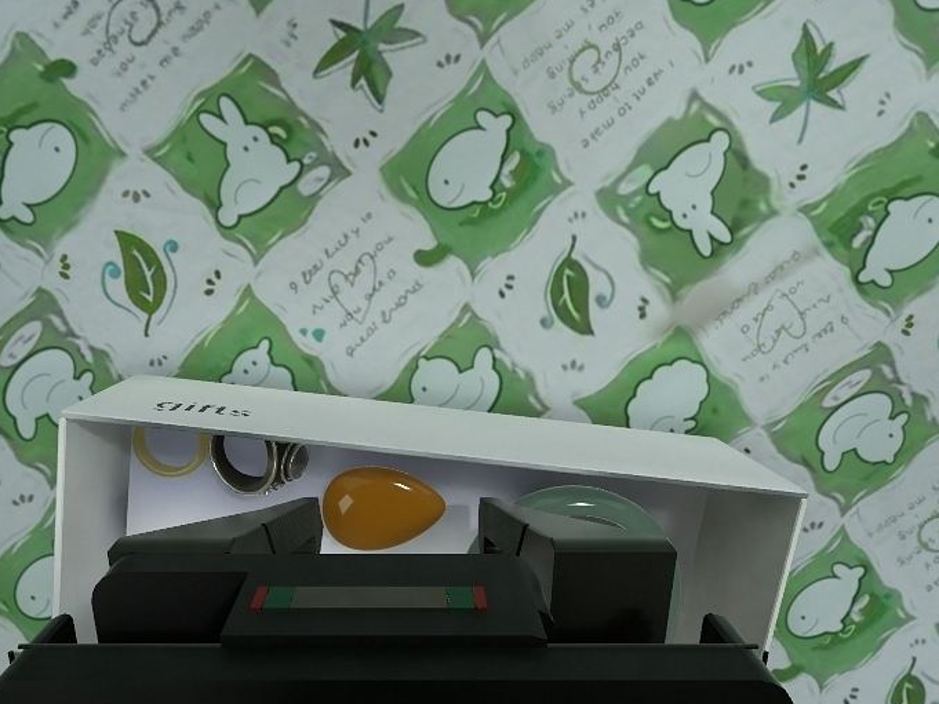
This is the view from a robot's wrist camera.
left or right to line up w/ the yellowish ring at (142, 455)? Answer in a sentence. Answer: It's left for the yellowish ring at (142, 455).
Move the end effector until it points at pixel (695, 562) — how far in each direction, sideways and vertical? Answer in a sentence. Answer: Correction is 0.097 m to the right and 0.023 m down.
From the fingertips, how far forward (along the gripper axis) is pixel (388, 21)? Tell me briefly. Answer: Still 0.034 m.
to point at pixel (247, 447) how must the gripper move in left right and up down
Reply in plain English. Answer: 0.048 m to the left and 0.018 m up in the gripper's frame.
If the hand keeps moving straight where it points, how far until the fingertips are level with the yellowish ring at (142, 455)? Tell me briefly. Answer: Something like 0.007 m.
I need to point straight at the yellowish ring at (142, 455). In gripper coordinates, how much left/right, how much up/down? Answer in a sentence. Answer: In the tool frame, pointing the fingers straight at the yellowish ring at (142, 455) calls for a shift of 0.078 m to the left and 0.017 m up.
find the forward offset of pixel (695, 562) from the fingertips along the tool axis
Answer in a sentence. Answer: Pixel (695, 562) is 0.011 m ahead.
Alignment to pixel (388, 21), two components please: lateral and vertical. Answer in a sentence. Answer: Move 0.003 m to the left and 0.142 m up to align with pixel (388, 21).
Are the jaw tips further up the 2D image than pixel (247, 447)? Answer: No.
